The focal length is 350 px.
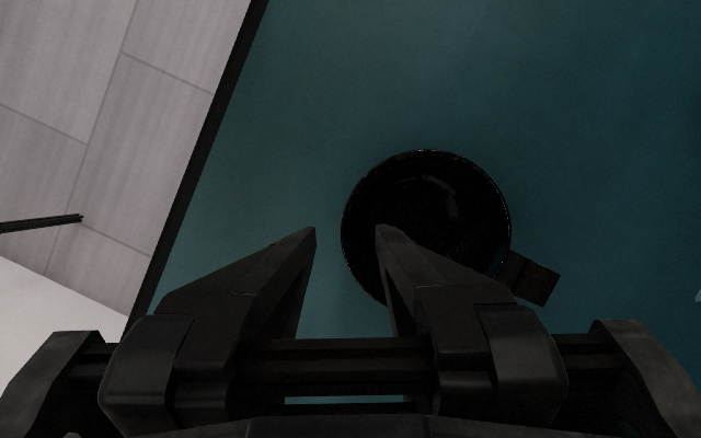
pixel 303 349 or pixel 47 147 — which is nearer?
pixel 303 349

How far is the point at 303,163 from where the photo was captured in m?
0.22

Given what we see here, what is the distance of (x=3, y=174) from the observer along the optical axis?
1023mm

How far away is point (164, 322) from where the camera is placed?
82mm

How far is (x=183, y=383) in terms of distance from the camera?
0.08m

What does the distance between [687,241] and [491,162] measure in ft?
0.41

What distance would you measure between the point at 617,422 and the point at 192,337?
102 mm

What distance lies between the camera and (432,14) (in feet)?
0.67

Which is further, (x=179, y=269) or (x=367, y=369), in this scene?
(x=179, y=269)

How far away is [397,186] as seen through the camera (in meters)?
0.19

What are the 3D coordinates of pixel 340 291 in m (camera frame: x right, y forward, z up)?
(-0.007, 0.226, -0.047)

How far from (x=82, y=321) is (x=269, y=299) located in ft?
3.60

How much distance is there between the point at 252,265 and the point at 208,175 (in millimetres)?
136

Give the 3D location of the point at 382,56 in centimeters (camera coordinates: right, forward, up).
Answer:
(1.9, 20.8, 9.7)

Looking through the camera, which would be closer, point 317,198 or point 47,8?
point 317,198

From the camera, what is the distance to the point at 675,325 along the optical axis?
21.2 cm

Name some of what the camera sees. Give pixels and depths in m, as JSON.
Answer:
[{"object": "black container", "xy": [486, 240], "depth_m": 0.174}]

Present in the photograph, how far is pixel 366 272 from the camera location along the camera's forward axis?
0.582 feet
